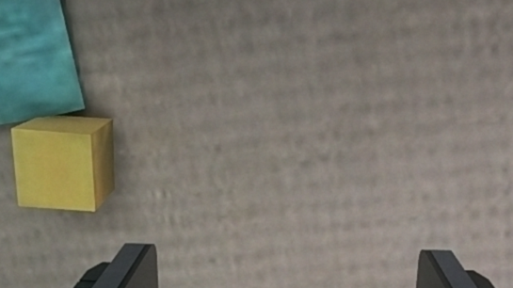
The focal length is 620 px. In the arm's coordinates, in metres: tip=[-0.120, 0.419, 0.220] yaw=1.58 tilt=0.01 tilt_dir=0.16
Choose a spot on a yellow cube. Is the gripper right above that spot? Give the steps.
Yellow cube: pixel (82, 147)
Spot straight below the gripper: (289, 146)
Offset right in the picture ≈ -0.089 m
Offset up in the picture ≈ 0.006 m
Picture right, in the arm's axes = (cos(yaw), sin(yaw)) = (cos(1.58), sin(1.58)) = (-0.009, 1.000)
Picture up, in the arm's axes = (-sin(yaw), cos(yaw)) = (-1.000, -0.009)
Move = offset right * picture right + offset up * picture up = -0.089 * (-0.009, 1.000) + 0.006 * (-1.000, -0.009) = (-0.005, -0.089) m
New position = tip + move = (-0.120, 0.419) + (-0.005, -0.089) = (-0.125, 0.330) m
Distance to move = sqrt((-0.005)^2 + (-0.089)^2) = 0.089 m
Lined up (within 0.02 m)? 0.089 >= 0.02, so no
